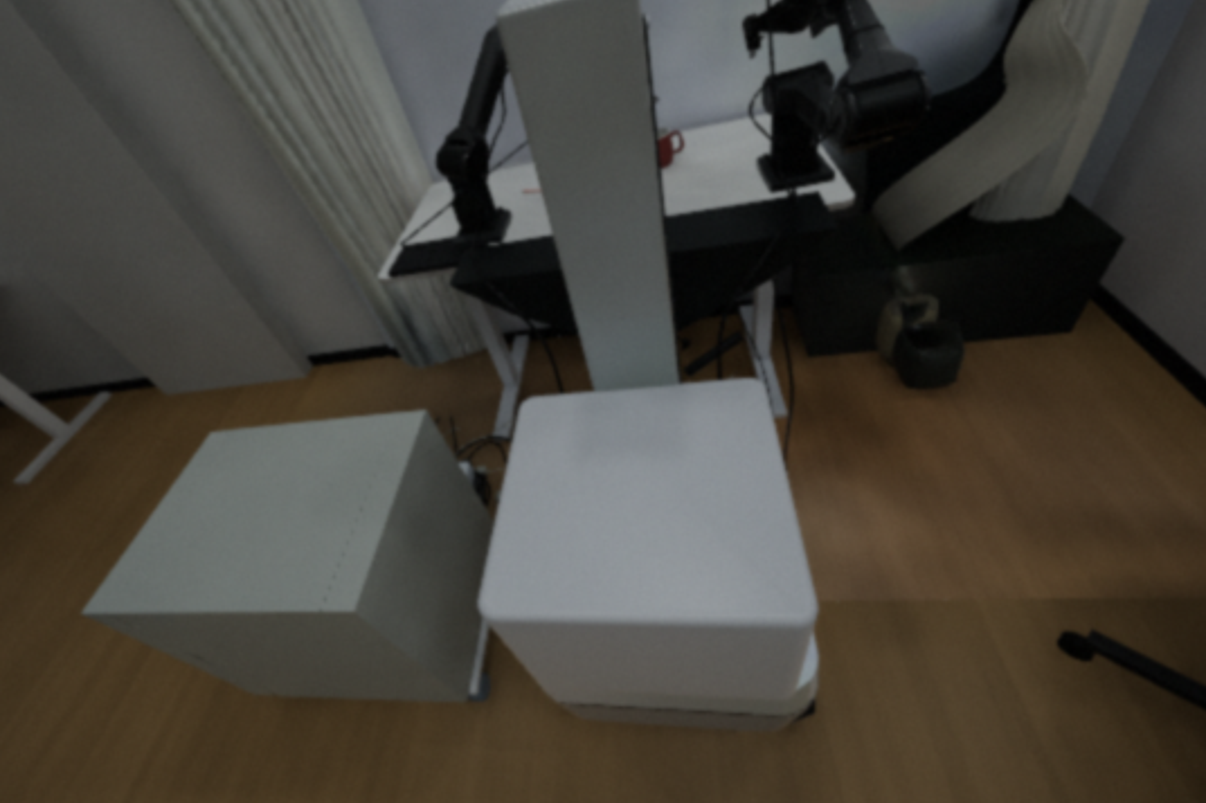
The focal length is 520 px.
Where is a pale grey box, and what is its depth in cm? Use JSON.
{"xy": [271, 583], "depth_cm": 93.8}
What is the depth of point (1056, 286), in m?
1.55
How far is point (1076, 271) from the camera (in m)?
1.51
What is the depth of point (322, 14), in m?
1.41
